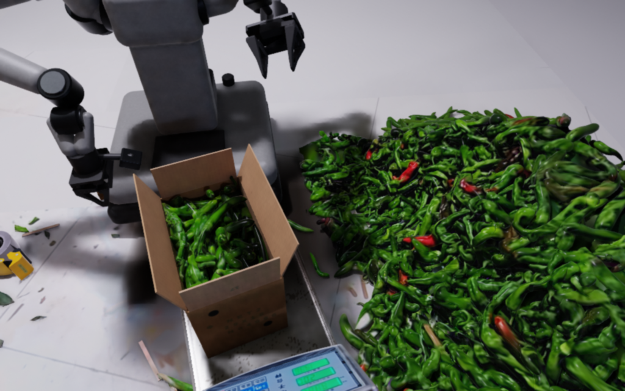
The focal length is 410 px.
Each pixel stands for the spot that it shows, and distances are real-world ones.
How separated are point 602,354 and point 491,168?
47.7cm

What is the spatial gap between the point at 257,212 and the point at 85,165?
1.198 ft

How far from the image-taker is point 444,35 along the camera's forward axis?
2020mm

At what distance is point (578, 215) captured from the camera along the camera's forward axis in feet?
2.928

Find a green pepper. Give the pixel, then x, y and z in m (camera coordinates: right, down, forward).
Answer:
[353, 341], at (0.095, 0.340, 0.963)

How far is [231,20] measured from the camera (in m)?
2.123

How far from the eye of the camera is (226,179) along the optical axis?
0.925 metres

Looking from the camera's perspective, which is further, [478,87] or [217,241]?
[478,87]

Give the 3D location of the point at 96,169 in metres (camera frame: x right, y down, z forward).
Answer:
(-0.453, -0.054, 0.863)

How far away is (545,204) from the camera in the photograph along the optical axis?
0.915 metres

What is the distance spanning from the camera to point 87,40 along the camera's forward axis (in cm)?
197.7

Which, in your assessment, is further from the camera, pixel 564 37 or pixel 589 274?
pixel 564 37

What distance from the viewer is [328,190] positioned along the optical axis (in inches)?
50.56

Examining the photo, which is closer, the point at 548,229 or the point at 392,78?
the point at 548,229

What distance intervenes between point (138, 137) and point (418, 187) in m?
0.841

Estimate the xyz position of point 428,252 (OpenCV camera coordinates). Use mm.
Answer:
(301, 149, 1073)

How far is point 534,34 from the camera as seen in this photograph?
202.6 cm

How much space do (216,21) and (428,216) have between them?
5.247ft
